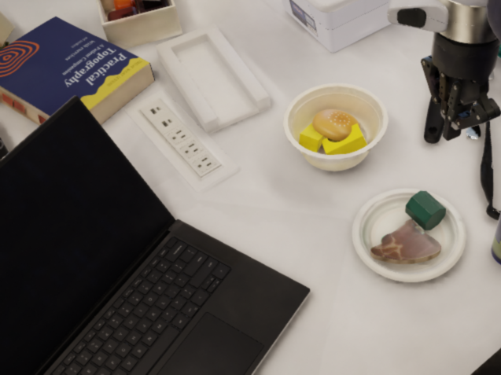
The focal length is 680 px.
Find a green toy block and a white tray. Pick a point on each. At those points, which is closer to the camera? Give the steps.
Green toy block: at (424, 202), depth ≈ 91.2 cm
White tray: at (215, 89), depth ≈ 112.4 cm
Compare the depths: 91.2 < 112.4
Closer to the camera: green toy block
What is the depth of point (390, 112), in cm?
107.9
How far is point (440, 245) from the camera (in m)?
0.901
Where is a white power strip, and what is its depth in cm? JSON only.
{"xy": [184, 145], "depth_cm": 105.7}
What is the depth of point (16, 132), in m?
1.107
